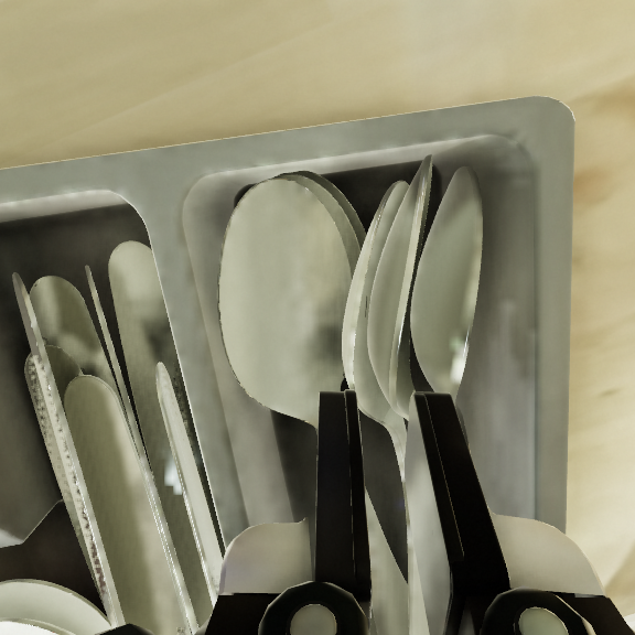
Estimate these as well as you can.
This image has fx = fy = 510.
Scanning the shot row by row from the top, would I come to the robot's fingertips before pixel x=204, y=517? yes
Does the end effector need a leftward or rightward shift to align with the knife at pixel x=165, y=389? left
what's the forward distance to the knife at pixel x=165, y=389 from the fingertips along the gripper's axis 2.5 centimeters
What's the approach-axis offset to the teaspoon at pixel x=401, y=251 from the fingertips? 1.2 centimeters
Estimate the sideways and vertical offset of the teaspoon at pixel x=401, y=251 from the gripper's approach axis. 0.3 centimeters to the right, then 3.3 centimeters up
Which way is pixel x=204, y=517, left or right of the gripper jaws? left
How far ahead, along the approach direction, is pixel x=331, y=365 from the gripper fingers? 2.8 centimeters
